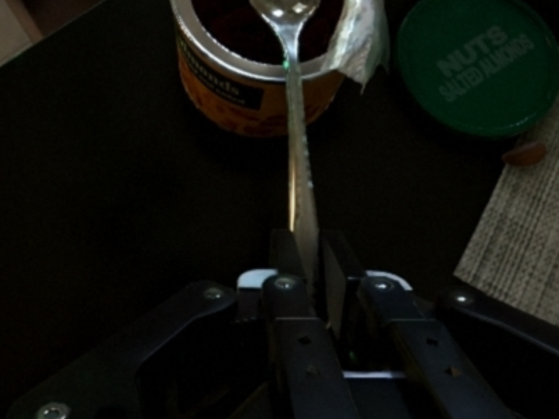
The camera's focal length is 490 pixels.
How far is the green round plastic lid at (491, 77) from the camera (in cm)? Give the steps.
Actual span ~ 8.7 cm
Endpoints: (417, 3), (536, 122)
Apparent span = sqrt((536 - 417)**2 + (122 - 3)**2) = 168 px
Depth = focal length * actual span / apparent span = 490 * 8.7 / 168 = 25.4 cm
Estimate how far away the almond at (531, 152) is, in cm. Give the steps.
Actual span ~ 2.0 cm
Endpoints: (507, 163), (546, 147)
Apparent span = sqrt((546 - 507)**2 + (163 - 147)**2) = 42 px
Depth = focal length * actual span / apparent span = 490 * 2.0 / 42 = 23.3 cm
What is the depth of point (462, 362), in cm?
9.1
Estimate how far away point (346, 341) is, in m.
0.141
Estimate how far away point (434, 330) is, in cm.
10.1
